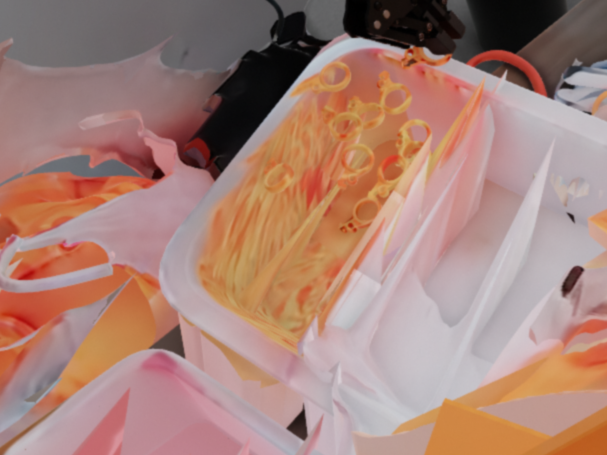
Question: Quick sanity check: the spot at pixel (186, 317) more than 400 millimeters out from the camera? Write 1 for yes and 0 for no.
Answer: 1

Question: Compute the depth of the spot at pixel (103, 366) in camera coordinates. I need it in mm.
Answer: 885 millimeters

Question: For this image, determine the depth of the spot at pixel (419, 6). I need it in mm.
Answer: 615 millimeters

Question: Estimate the distance between the camera and the spot at pixel (410, 387). I need it in mm.
Answer: 676 millimeters

Question: For this image, determine the depth of the spot at pixel (569, 304). I need it in mm.
Answer: 541 millimeters

Question: Would you say the spot at pixel (182, 74) or the spot at pixel (595, 200) is farther from the camera?
Answer: the spot at pixel (182, 74)

